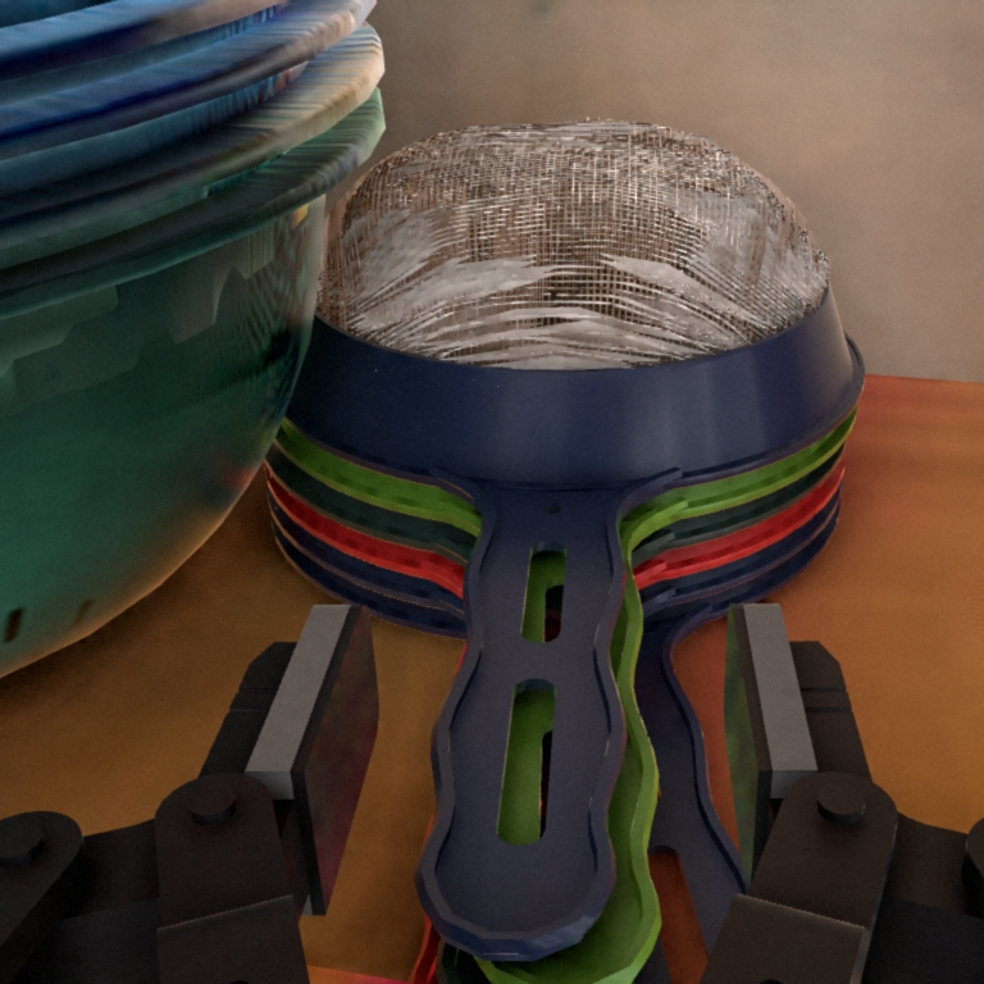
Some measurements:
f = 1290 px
Should the arm shift up or down, in the image from its camera, to be aimed at pixel (195,196)? Return JSON.
Answer:
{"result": "up"}
left or right of the jaws: the blue strainer at (473,445)
Return JSON.
Answer:
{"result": "left"}
Is pixel (303,550) less than 9 in away from the gripper tips or not? Return JSON.
Answer:
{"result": true}
Sideways, where's pixel (195,196) compared to the fingertips (inches)? Return JSON. Count left as positive.
Answer:
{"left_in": 2.3}
In gripper-forward terms, how far away is the blue strainer at (473,445) from the tips (inches)? Return JSON.
Answer:
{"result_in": 3.8}
